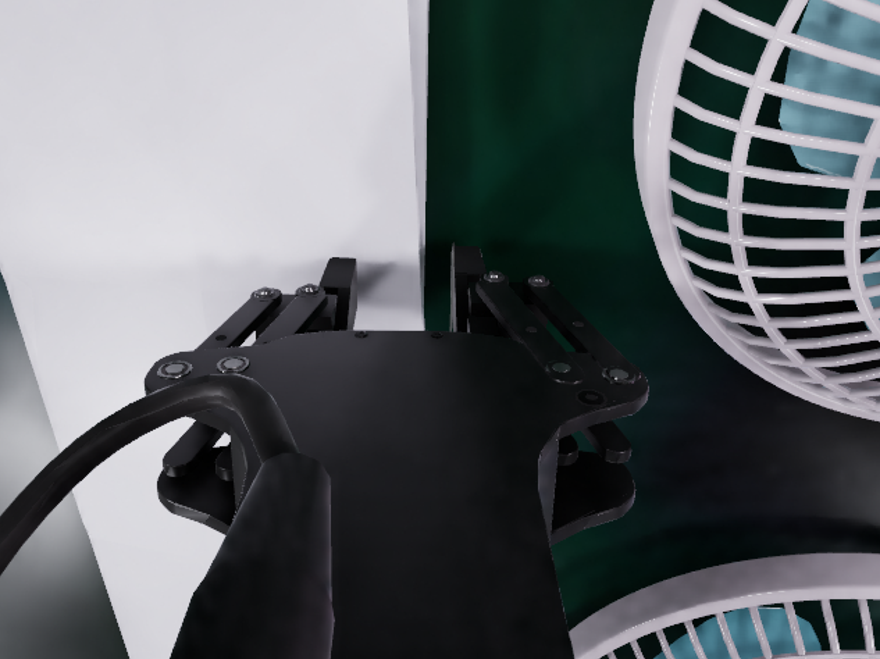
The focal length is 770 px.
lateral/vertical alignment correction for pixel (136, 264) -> left 7.5 cm, up 0.1 cm
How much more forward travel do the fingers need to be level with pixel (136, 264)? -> 0.8 cm
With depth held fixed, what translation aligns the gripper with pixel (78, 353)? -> left 10.0 cm, down 3.3 cm
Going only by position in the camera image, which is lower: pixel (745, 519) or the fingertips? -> pixel (745, 519)
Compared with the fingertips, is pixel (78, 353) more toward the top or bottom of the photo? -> bottom
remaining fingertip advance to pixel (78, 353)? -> 1.7 cm
